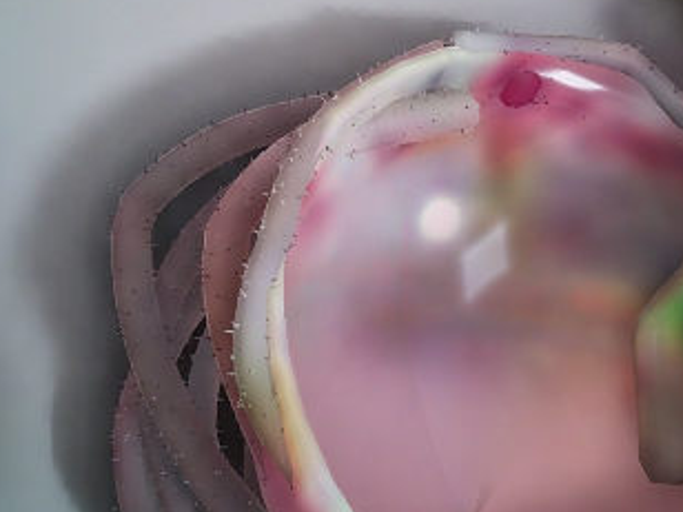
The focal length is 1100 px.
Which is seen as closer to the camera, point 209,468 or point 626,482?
point 209,468

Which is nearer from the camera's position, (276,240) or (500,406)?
(276,240)

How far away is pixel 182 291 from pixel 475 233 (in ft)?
0.17

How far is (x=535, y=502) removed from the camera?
18.2cm

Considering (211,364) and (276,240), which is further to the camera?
(211,364)

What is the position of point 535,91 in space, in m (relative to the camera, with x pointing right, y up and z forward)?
(0.030, 0.026, 0.176)

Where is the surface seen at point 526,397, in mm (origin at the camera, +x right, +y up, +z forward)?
(31, -24, 186)

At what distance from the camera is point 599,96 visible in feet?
0.59

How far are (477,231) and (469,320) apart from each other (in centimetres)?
1.5

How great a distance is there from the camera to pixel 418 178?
175 mm

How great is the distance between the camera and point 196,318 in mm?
165

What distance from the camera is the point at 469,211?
0.18 meters

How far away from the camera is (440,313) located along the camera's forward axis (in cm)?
18.2

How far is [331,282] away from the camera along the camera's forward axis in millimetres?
169

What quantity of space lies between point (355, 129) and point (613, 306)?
2.32 inches

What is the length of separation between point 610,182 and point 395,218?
0.04m

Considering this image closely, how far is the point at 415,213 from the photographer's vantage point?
0.18 m

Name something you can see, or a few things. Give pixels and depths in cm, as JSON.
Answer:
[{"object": "pink bowl", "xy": [462, 191], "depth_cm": 18.0}]
